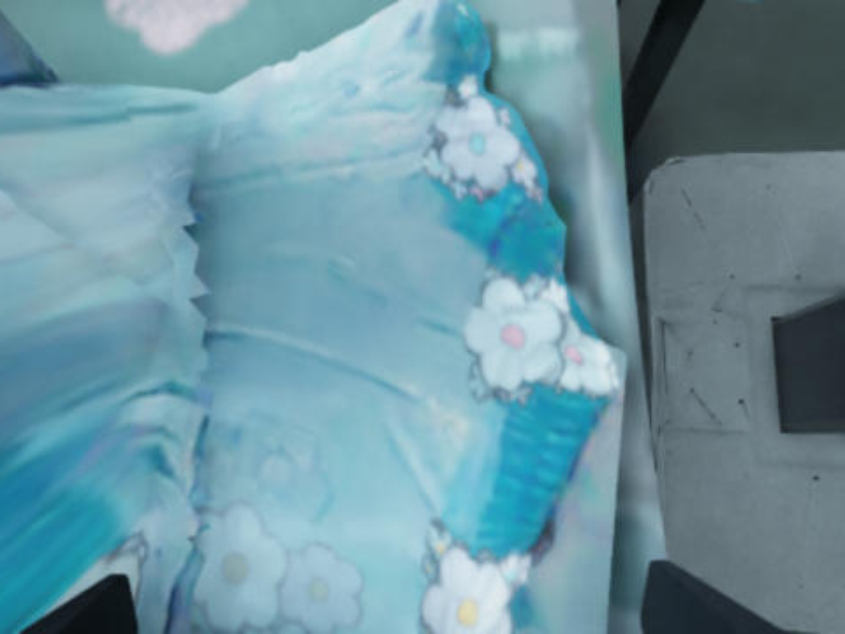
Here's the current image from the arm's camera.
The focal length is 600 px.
<question>The light blue floral garment located at (374, 501): nearer than 4 centimeters to the end effector's fingertips? Answer in JSON.</question>
<answer>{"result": true}</answer>
<question>Tell me the sideways offset of the spot at (227, 414) relative to the end effector. Measure in centimeters. Answer in JSON. Positive means right.</question>
<answer>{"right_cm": -3.4}</answer>
<question>What's the planar correction from the current tool axis to the spot at (138, 407) (centimeters)? Answer in JSON. Use signs: + is right and up.</question>
<answer>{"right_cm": -5.0, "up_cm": 2.3}</answer>
<question>How close are the fingertips to the spot at (541, 175), distance-wise (centimeters)? Answer in JSON.</question>
<answer>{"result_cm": 8.8}</answer>
<question>Report the spot at (227, 414)'s offset above or below the gripper's aim line in the gripper's own frame. Measure in centimeters. Answer in JSON. Positive means up.</question>
<answer>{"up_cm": 1.8}</answer>
<question>How deep is the spot at (227, 414) relative to the fingertips, in the gripper's pointing direction (centimeters)? Answer in JSON.</question>
<answer>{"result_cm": 3.1}</answer>
